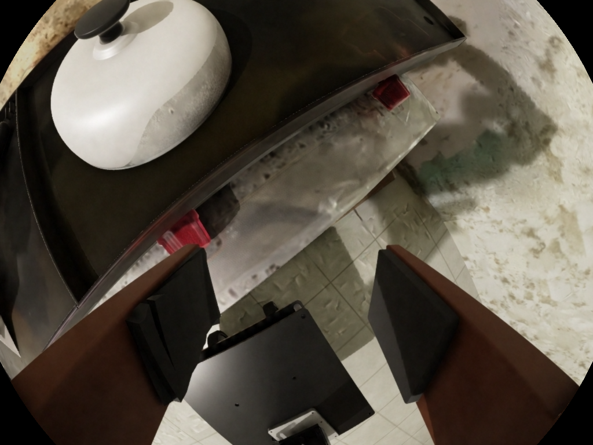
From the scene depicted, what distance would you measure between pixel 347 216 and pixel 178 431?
1.50 meters

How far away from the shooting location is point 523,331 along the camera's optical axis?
0.83 meters

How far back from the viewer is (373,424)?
93.7 cm

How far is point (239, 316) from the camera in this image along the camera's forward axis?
34.71 inches

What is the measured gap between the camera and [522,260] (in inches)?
27.64

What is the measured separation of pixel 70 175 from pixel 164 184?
0.10 m

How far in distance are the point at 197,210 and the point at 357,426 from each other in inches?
58.84

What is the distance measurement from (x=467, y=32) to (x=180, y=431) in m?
2.15

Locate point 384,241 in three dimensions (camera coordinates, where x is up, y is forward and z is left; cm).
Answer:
(-9.1, 103.2, -42.7)

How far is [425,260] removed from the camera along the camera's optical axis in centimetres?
107.0

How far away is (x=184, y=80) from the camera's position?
10.2 cm

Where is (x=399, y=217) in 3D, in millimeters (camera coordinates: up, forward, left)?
(25, 1059, -519)

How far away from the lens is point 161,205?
13.5 cm

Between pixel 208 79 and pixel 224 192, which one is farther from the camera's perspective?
pixel 224 192

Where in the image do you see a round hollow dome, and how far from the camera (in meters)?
(122,77), 0.082 meters

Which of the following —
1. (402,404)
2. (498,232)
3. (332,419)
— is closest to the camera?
(332,419)

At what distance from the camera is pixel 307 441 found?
1.478ft

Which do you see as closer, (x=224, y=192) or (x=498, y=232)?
(x=224, y=192)
